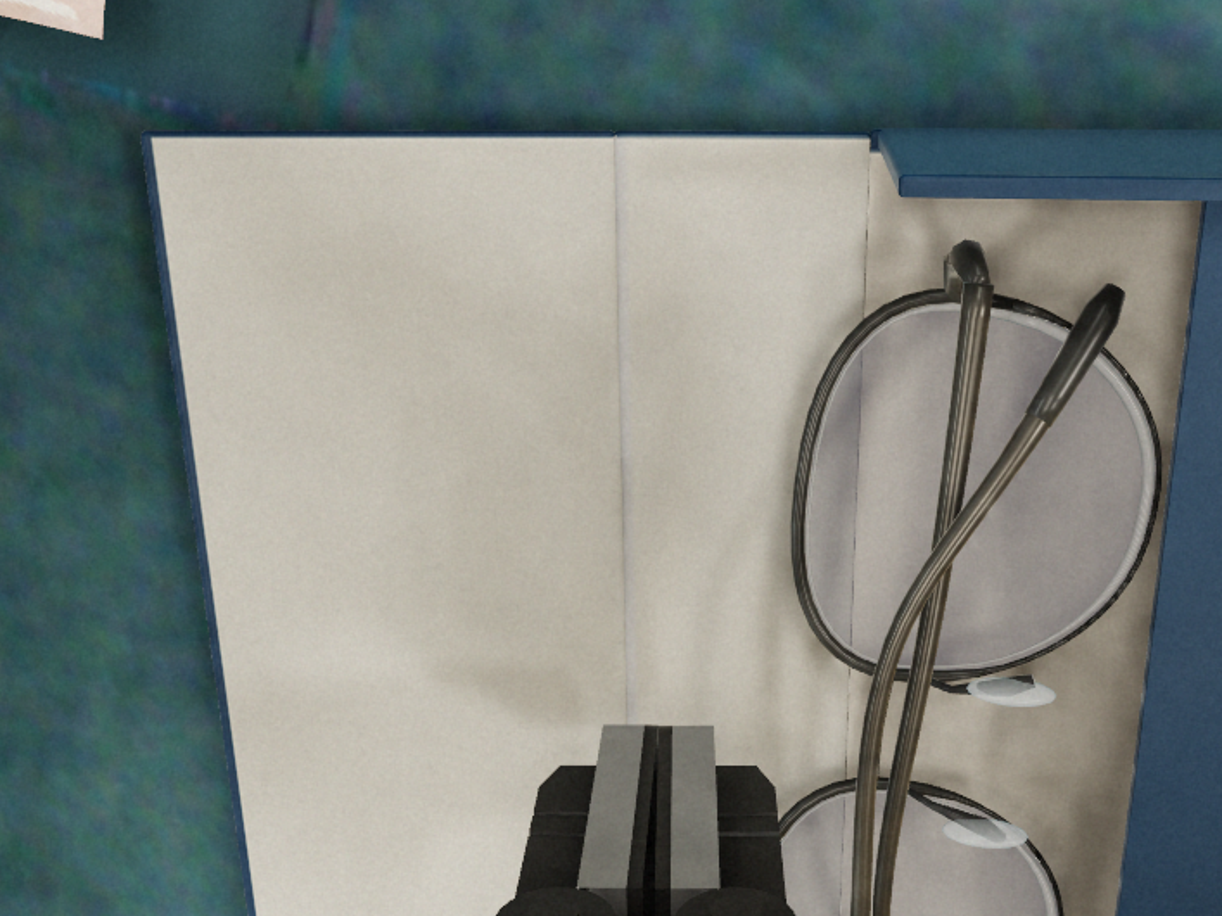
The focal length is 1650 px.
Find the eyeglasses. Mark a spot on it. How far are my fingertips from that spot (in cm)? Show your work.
Where the fingertips would meet: pixel (659, 820), depth ≈ 19.9 cm
Eyeglasses: pixel (991, 553), depth ≈ 21.1 cm
Ahead = object depth - fingertip depth = 21.1 - 19.9 = 1.2 cm
Right of the fingertips ≈ 4.2 cm
Down from the fingertips ≈ -3.2 cm
Straight-line distance = sqrt(ahead^2 + right^2 + down^2) = sqrt(1.2^2 + 4.2^2 + (-3.2)^2) = 5.4 cm
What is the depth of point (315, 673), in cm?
22.0
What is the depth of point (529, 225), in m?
0.20
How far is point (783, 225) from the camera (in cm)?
19.6
